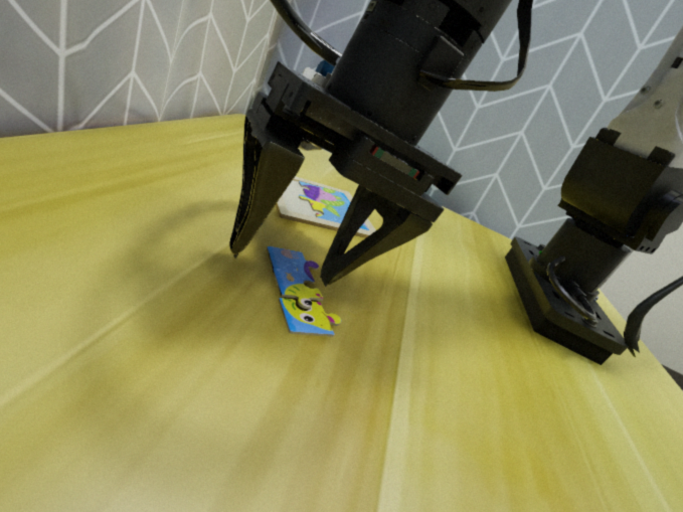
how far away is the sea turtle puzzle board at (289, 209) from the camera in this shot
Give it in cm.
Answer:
36.1
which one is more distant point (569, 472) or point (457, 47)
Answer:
point (569, 472)
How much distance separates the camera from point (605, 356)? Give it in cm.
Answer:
35.8
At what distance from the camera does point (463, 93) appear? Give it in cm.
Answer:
59.9
